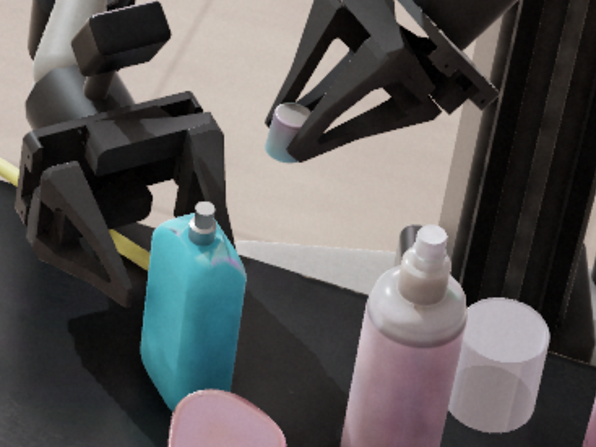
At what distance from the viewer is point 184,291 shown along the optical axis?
4.841ft

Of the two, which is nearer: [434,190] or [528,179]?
[528,179]

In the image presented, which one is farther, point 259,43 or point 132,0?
point 259,43

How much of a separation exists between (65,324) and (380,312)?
0.222 meters

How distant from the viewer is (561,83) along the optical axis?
2145mm

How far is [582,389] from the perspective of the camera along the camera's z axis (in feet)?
5.228

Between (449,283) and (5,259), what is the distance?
29.1 centimetres

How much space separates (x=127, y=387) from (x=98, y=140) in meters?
0.135

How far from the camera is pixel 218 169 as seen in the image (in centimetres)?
154.5

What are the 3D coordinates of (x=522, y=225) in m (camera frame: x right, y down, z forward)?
(0.175, 0.001, 2.251)

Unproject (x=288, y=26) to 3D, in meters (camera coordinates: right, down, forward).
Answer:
(-0.010, -0.207, 3.033)

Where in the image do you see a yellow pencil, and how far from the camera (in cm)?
[2, 169], 165.6 cm

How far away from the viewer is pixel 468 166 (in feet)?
7.364

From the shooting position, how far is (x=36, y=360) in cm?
156.3

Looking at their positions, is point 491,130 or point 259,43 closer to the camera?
point 491,130

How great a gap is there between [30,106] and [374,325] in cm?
25.8

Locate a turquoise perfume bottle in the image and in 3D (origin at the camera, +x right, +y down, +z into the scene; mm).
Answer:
[190, 296], at (-55, 37, 1472)

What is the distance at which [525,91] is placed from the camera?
217.1cm

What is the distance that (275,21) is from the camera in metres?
3.037
